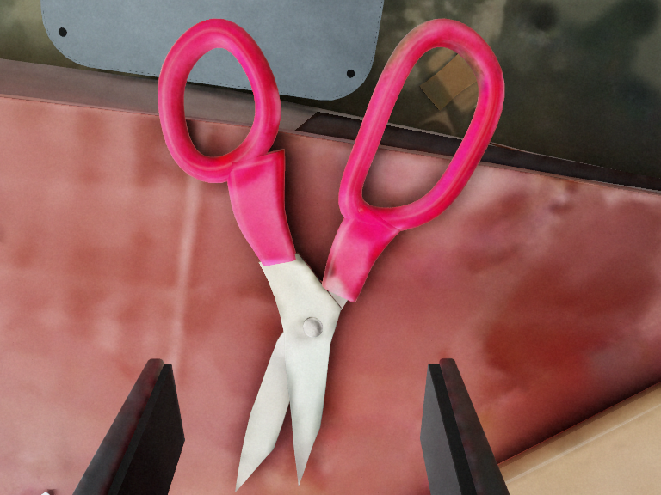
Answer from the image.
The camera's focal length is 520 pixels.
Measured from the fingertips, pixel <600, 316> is 132mm away.
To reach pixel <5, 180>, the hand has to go left.
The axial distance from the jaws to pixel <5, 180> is 73mm.
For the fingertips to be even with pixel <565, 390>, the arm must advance 56mm.
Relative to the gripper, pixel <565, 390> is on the right.
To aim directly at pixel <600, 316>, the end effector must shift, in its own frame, down.
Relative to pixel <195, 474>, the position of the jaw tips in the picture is higher.
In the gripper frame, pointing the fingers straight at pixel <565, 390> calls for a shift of 105mm right and 47mm down.
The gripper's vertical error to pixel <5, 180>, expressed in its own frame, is 39mm up.
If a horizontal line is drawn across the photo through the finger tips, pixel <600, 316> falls above it.
